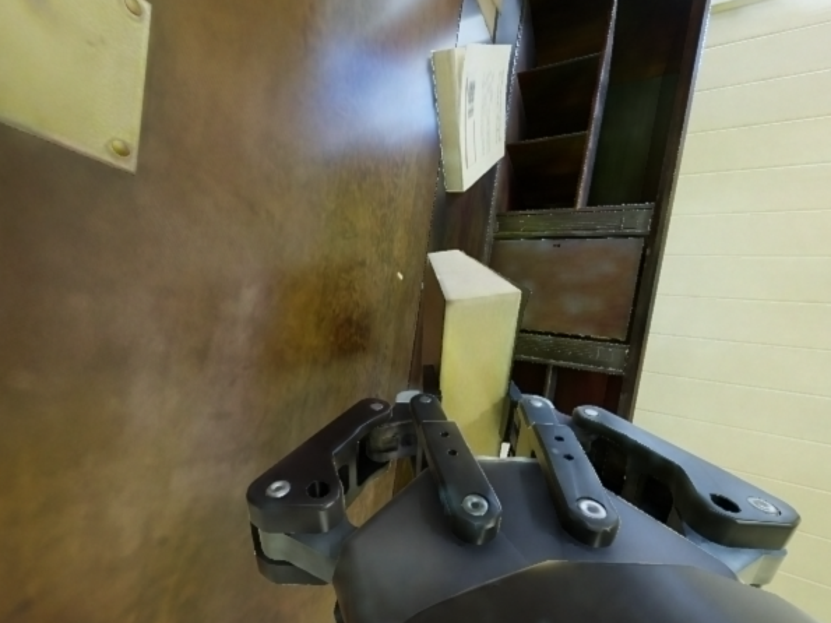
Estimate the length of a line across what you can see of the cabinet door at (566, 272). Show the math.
Actual span ≈ 15.3 cm
Opposite edges: (566, 238), (566, 333)
Span in the image = 333 - 238 = 95 px
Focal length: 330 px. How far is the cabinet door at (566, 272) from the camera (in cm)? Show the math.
Depth = focal length × actual span / span in the image = 330 × 15.3 / 95 = 53.1 cm
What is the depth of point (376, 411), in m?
0.117
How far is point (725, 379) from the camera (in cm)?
64.9
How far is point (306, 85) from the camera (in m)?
0.227
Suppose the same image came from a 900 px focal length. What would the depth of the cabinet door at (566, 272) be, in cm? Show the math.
Depth = focal length × actual span / span in the image = 900 × 15.3 / 95 = 144.9 cm
